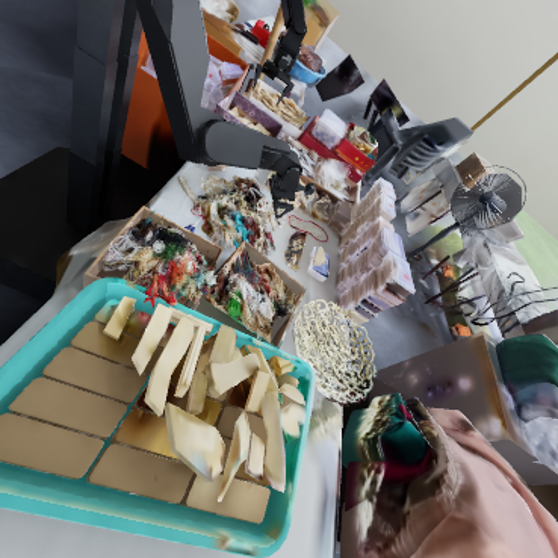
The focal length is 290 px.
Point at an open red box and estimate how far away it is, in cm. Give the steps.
Pixel: (371, 159)
Edges: (344, 136), (373, 165)
Size in the image = √((373 - 344)² + (165 - 136)²) = 41 px
Physical size ≈ 19.2 cm
Distance from the camera = focal length · physical size / size in the image = 290 · 19.2 / 41 = 135.8 cm
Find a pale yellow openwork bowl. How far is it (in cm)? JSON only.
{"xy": [307, 339], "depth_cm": 80.4}
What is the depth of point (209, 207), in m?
0.855
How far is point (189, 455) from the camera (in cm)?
42.8
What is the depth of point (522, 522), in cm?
64.1
